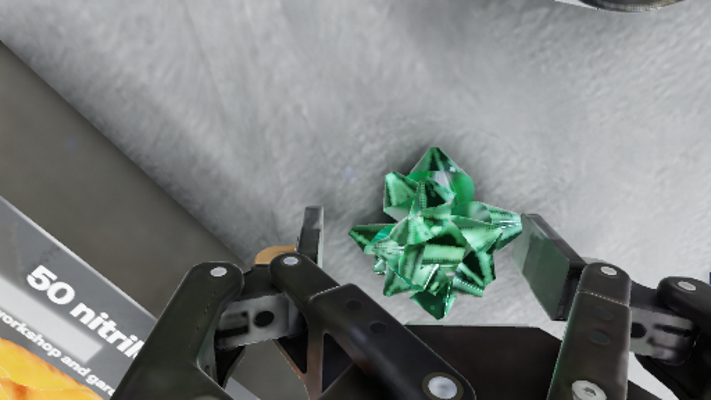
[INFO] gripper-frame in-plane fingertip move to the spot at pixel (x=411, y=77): 4 mm to the left, 56 mm up
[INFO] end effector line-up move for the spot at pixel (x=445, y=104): 9 mm to the right, 46 mm up
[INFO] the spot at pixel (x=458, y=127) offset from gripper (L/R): 15 mm to the right
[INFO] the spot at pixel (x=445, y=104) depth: 162 mm
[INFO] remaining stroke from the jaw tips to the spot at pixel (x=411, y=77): 7 mm
